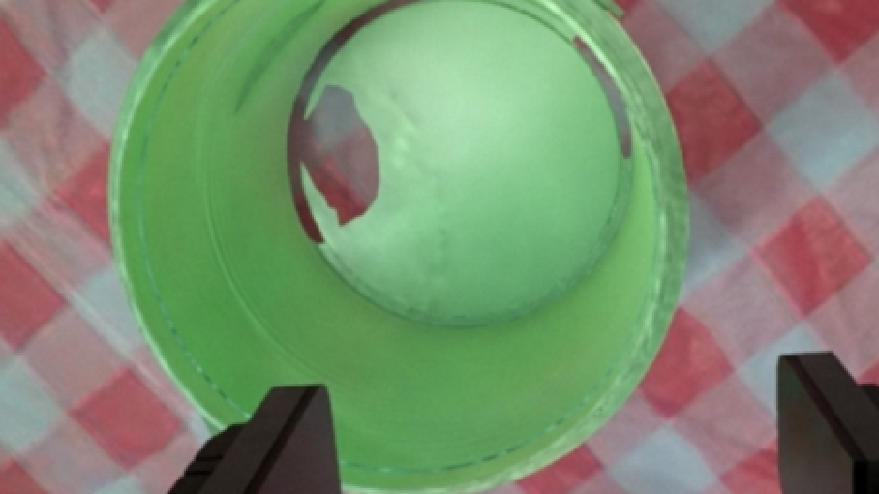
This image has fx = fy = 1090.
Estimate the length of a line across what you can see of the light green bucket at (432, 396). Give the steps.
True size: about 14.3 cm
Opposite edges: (116, 264), (681, 151)
Apparent size = sqrt((681 - 116)^2 + (264 - 151)^2) = 576 px
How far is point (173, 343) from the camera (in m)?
0.28
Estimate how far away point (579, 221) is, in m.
0.38
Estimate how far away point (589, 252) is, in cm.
38.4
